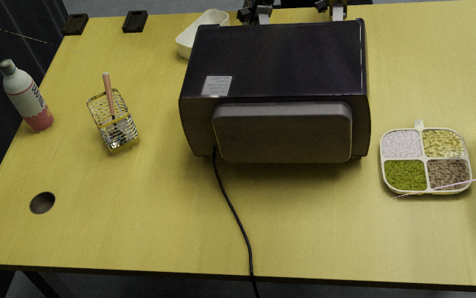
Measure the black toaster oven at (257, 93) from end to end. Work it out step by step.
Actual span ≈ 34.8 cm
Endpoints: (179, 97), (369, 89)
Span in pixels = √((369 - 179)² + (97 - 89)²) = 190 px
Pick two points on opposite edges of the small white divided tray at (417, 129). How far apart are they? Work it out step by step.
Actual span ≈ 16.7 cm
Endpoints: (380, 156), (468, 156)
Span in pixels = 468 - 380 = 88 px
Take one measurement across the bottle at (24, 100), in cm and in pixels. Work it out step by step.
Actual span ≈ 6.6 cm
Endpoints: (14, 107), (40, 92)
Span in pixels = √((40 - 14)² + (107 - 92)²) = 30 px
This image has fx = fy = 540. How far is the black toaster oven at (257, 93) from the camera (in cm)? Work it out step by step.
Distance from the camera = focal length × actual span / span in pixels = 540 × 34.8 / 190 = 98.9 cm
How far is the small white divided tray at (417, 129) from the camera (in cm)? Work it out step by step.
Distance from the camera = focal length × actual span / span in pixels = 540 × 16.7 / 88 = 102.5 cm
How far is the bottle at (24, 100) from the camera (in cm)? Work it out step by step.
Distance from the camera = focal length × actual span / span in pixels = 540 × 6.6 / 30 = 118.8 cm
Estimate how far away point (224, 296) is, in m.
1.76
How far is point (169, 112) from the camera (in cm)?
128.5
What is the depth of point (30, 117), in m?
1.26
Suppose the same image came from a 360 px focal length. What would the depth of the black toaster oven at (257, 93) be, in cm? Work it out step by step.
Distance from the camera = focal length × actual span / span in pixels = 360 × 34.8 / 190 = 65.9 cm
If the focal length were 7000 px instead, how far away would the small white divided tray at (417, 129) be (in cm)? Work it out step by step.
Distance from the camera = focal length × actual span / span in pixels = 7000 × 16.7 / 88 = 1328.4 cm
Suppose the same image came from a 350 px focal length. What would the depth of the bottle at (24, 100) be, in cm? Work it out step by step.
Distance from the camera = focal length × actual span / span in pixels = 350 × 6.6 / 30 = 77.0 cm
